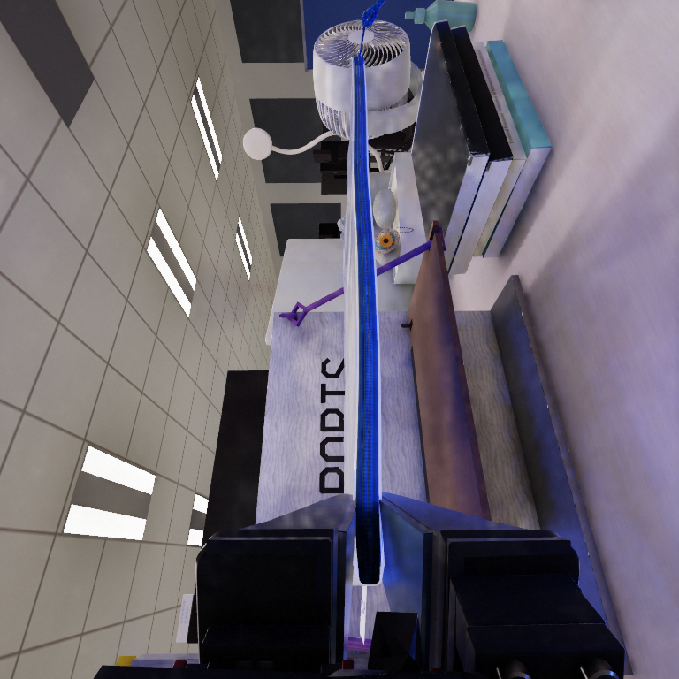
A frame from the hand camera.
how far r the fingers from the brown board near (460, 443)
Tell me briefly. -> Distance is 20.6cm.
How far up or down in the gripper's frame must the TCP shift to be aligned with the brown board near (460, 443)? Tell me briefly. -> It's 4.1cm down in the gripper's frame.
